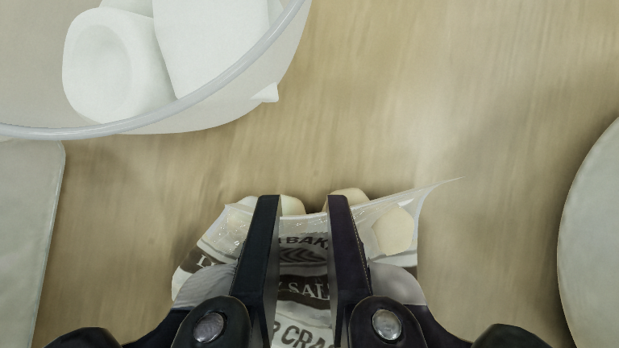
The z-distance from the camera to pixel (326,238) is 7.5 centimetres.
Comparing pixel (585,309) with pixel (269,305), the nearer to the camera is pixel (269,305).
The camera is separated from pixel (502,177) by 10.1 centimetres.
From the lens, pixel (467,239) is about 10.1 centimetres away.
Of pixel (472,205) and pixel (128,76), the more remote from the camera is pixel (472,205).
